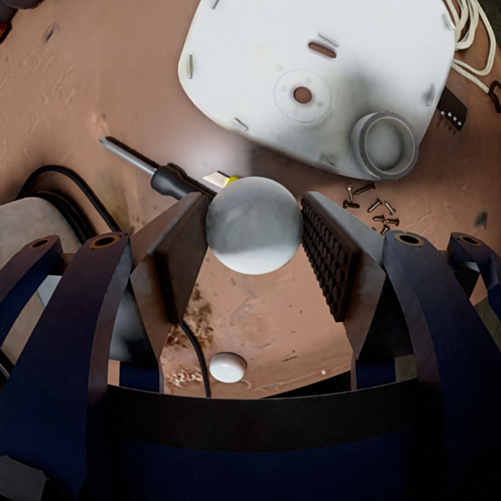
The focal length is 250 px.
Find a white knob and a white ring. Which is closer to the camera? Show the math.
White knob: at (244, 240), depth ≈ 8.9 cm
White ring: at (403, 124), depth ≈ 12.5 cm
Comparison: 8.9 < 12.5
Closer to the camera: white knob
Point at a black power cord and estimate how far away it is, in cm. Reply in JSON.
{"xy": [87, 193], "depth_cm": 18.1}
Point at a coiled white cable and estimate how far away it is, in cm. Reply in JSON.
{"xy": [453, 65], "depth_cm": 11.4}
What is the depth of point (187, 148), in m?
0.17
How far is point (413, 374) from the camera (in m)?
1.22
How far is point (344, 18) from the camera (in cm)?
11.1
